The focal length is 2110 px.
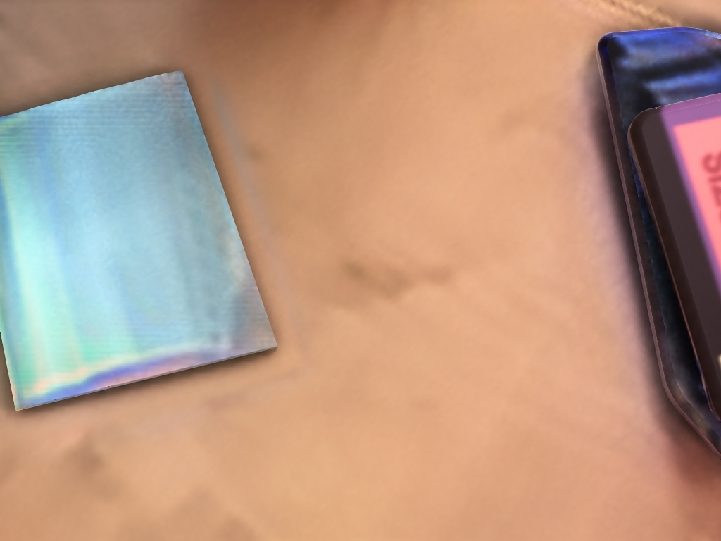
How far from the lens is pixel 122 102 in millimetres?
1039

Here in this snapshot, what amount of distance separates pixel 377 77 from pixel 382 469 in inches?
7.69

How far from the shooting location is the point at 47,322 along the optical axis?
101.9 centimetres

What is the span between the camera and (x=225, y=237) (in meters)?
1.030

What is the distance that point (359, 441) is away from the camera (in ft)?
3.350

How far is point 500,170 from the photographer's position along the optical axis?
104.6 centimetres

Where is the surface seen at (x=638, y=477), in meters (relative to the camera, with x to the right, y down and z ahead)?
(0.134, 0.100, 1.020)

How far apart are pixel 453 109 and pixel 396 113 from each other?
0.093ft

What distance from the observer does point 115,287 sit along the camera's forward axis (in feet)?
3.355

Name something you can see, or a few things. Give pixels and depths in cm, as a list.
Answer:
- light blue packet (146, 218): 102.9 cm

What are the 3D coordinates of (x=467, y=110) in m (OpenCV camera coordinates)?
(0.053, -0.079, 1.051)

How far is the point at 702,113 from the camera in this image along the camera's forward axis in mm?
1022

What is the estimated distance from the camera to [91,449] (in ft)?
3.340

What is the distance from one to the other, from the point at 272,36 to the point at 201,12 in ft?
0.124

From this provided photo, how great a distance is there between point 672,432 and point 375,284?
0.161 meters
